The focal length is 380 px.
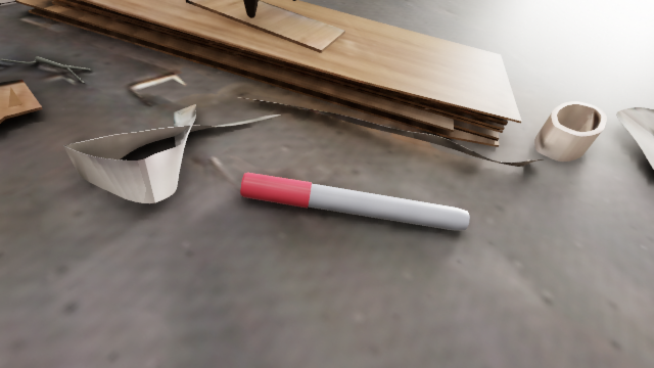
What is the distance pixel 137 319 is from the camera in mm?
178

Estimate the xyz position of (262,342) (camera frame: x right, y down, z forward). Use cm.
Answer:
(-3.1, 7.5, 17.9)

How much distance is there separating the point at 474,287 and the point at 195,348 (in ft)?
0.508

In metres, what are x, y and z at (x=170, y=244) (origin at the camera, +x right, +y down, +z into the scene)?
(-0.087, 0.034, 0.211)

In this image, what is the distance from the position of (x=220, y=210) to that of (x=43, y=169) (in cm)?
11.3

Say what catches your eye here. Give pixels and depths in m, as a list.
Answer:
- white marker (403, 215): 0.242 m
- white loose strips (152, 176): 0.214 m

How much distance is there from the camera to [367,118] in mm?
343

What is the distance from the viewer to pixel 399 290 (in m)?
0.213

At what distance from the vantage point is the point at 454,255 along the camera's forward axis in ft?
0.784

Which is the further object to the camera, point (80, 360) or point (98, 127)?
point (98, 127)

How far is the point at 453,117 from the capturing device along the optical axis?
33.5 centimetres

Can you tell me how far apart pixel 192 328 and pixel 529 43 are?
61.0cm

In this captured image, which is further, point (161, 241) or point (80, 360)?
point (161, 241)

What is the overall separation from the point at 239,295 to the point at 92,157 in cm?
11.1

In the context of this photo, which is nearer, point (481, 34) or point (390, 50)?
point (390, 50)

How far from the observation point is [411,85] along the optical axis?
0.331 m

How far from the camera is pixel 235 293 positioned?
0.196m

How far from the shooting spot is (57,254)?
7.72 inches
